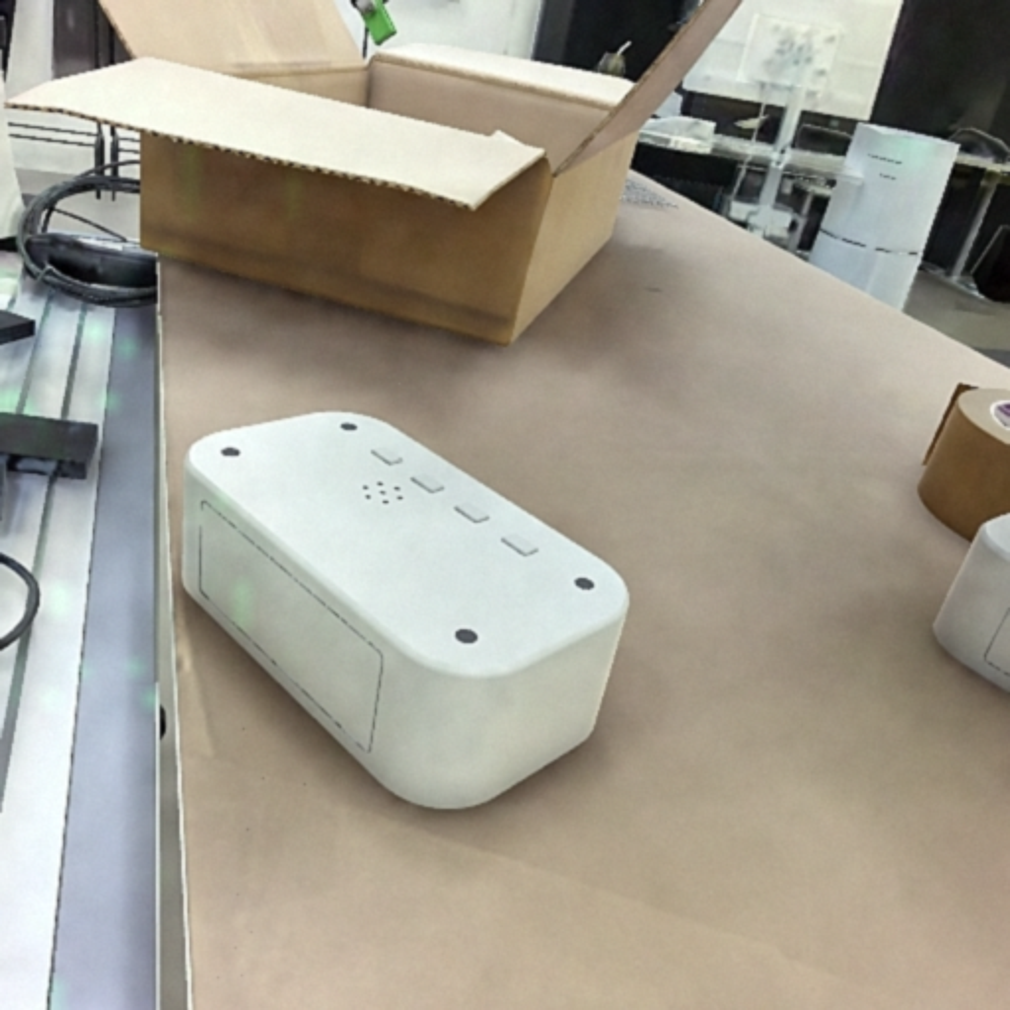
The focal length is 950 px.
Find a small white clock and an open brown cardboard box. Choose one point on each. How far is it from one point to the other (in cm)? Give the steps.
Small white clock: pixel (527, 620), depth ≈ 23.7 cm
Open brown cardboard box: pixel (344, 204), depth ≈ 54.0 cm
Offset in the image plane ≈ 22.3 cm
Depth offset = 54.0 - 23.7 = 30.3 cm
Straight-line distance = √(offset in the image plane² + depth offset²) = √(22.3² + 30.3²) = 37.6 cm
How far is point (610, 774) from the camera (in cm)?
26.0
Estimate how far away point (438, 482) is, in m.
0.291
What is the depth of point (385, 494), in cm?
28.1
